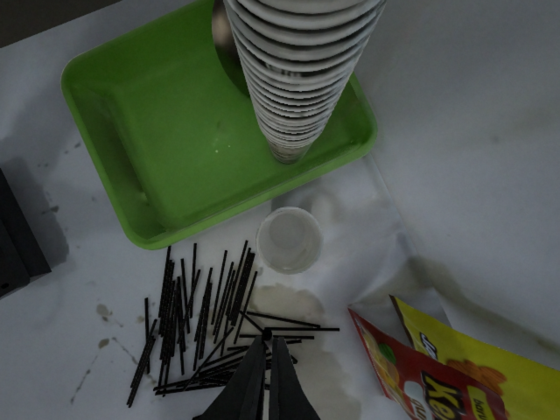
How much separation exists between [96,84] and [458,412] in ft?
1.87

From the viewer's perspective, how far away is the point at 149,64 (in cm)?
24.7

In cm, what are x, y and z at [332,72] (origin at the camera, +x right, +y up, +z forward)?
(2.6, 6.8, 8.0)

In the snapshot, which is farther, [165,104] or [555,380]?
[165,104]

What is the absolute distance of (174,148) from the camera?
0.25 m

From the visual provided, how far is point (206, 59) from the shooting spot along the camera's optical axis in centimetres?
25.5

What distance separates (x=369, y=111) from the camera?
21.2 cm

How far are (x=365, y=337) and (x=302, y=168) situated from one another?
0.26 meters

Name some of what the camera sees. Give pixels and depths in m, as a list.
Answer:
- red snack bag [434, 384]: 0.152 m
- paper cup [289, 228]: 0.248 m

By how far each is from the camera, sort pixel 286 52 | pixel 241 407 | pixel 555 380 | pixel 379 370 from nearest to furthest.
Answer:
pixel 241 407, pixel 286 52, pixel 555 380, pixel 379 370

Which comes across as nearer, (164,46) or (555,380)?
(555,380)

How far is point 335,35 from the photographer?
61 millimetres

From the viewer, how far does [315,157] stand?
252 mm

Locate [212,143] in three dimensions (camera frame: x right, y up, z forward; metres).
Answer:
(-0.106, 0.103, 0.254)

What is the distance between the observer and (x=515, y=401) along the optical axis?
0.15 m

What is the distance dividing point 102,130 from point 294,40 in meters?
0.32

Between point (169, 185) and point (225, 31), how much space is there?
0.21 m

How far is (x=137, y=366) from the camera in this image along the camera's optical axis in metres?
0.25
